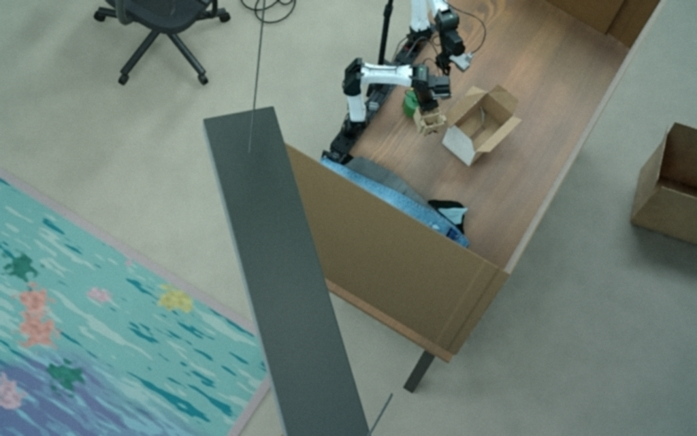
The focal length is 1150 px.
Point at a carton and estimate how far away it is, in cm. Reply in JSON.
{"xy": [502, 112], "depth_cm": 458.5}
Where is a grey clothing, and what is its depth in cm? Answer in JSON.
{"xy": [366, 165], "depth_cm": 447.6}
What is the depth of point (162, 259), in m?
5.018
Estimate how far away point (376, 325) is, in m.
5.011
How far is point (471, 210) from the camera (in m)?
4.474
